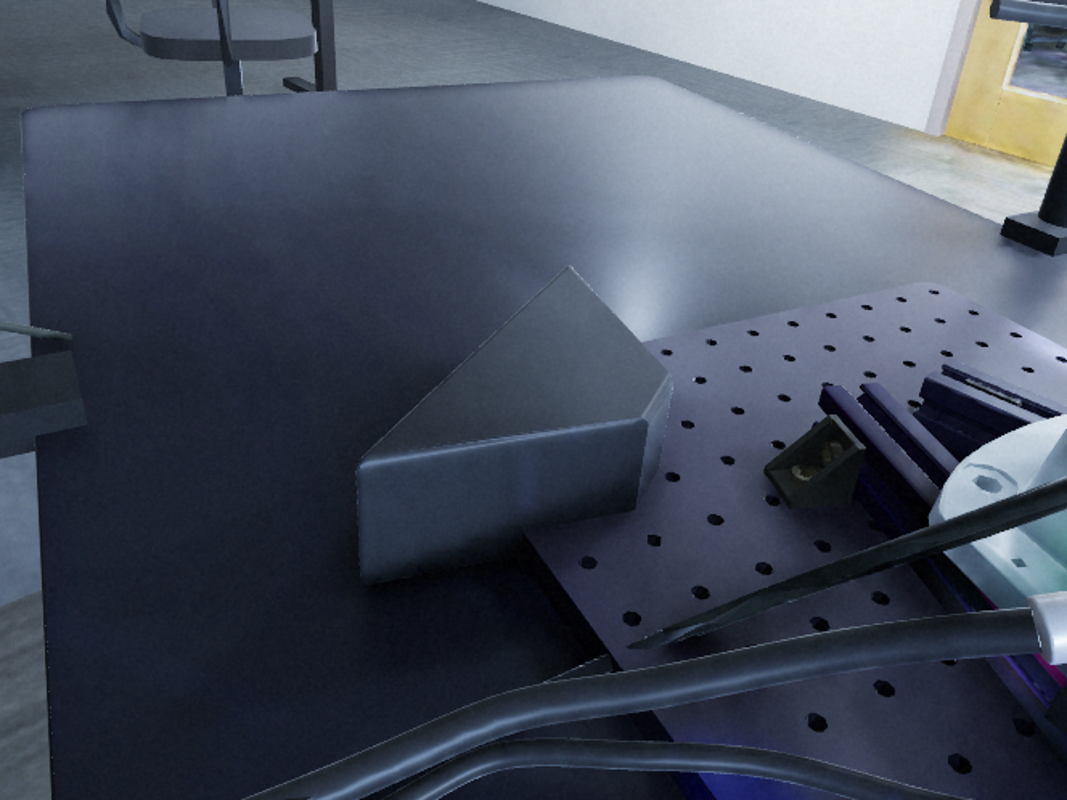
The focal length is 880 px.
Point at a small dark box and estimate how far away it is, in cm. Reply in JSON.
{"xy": [548, 431], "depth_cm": 27.5}
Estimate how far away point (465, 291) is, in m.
0.469
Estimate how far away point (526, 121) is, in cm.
76.3
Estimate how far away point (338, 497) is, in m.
0.318
